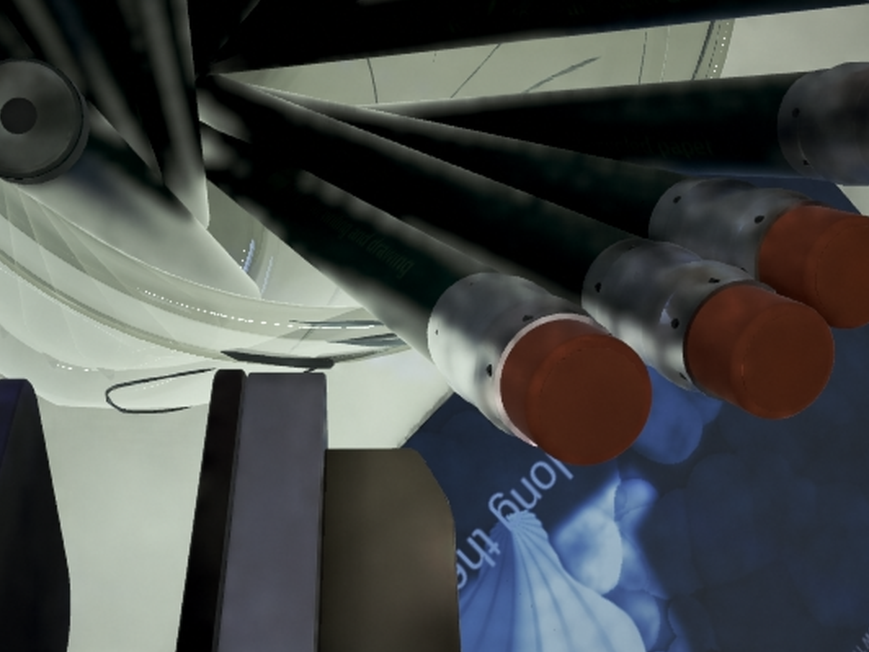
Is the surface at (851, 554) inside 100 mm of the manipulator's finger tips?
nope
What is the Euclidean distance from the gripper fingertips to the surface at (505, 103) (mm)?
65 mm
sideways move needed to align with the surface at (557, 249) (mm)?
28 mm right
how far till the fingertips are even with the surface at (557, 249)
Answer in mm.
17 mm
